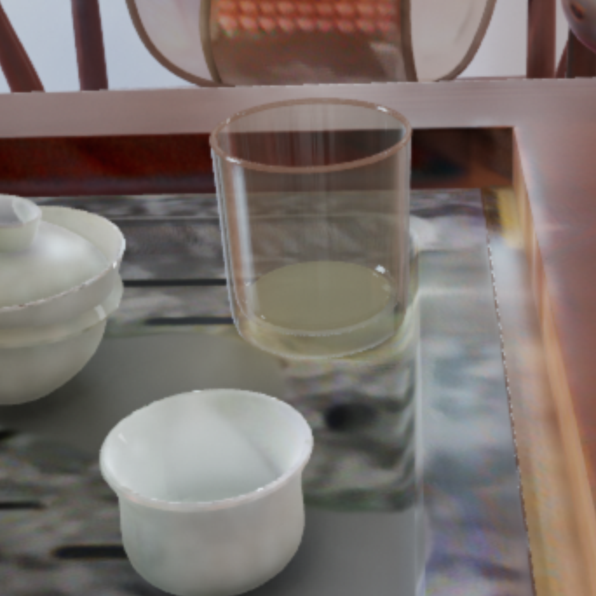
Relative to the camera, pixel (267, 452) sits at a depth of 0.45 meters.
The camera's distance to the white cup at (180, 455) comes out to 0.45 meters.
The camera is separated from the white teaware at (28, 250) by 0.51 meters.
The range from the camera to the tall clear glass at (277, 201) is 0.51 meters.
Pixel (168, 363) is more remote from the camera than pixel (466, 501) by 0.11 meters.
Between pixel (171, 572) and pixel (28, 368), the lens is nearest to pixel (171, 572).
